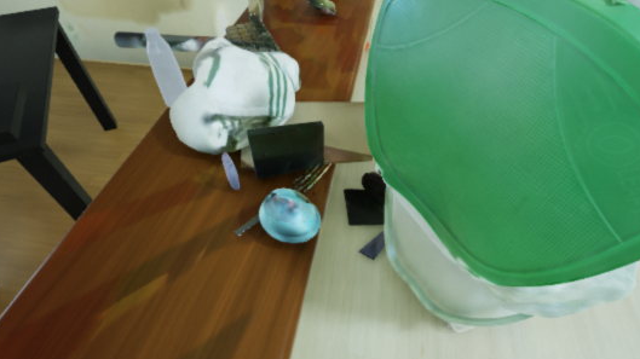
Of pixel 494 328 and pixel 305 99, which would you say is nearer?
pixel 494 328

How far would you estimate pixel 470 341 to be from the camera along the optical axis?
486mm

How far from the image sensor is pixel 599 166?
202 mm

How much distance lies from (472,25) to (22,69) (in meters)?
1.639

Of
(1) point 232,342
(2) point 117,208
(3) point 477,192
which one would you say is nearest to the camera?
(3) point 477,192

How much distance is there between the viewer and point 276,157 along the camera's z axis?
0.472 m

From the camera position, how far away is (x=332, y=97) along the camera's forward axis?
62.0 centimetres

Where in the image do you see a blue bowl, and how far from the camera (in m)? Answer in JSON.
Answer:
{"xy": [304, 223], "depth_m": 0.394}

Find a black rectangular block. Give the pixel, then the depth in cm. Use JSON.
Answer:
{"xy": [304, 146], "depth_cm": 47.1}

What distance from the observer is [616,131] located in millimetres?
192

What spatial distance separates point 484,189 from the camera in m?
0.271

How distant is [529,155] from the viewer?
23.5 centimetres

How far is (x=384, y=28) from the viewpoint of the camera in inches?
12.82

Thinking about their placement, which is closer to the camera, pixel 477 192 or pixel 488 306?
pixel 477 192

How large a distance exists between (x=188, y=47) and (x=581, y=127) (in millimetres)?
702

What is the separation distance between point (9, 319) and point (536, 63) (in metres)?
0.539

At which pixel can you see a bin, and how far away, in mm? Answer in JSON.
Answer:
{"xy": [508, 85], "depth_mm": 237}

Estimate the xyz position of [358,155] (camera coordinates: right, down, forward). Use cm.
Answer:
(5.7, -3.6, 51.8)

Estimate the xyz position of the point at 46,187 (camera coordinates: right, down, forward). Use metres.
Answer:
(-0.912, 0.028, 1.178)

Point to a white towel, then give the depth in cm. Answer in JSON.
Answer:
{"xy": [254, 98], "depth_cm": 49.4}

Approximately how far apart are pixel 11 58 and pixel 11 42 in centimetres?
13.8
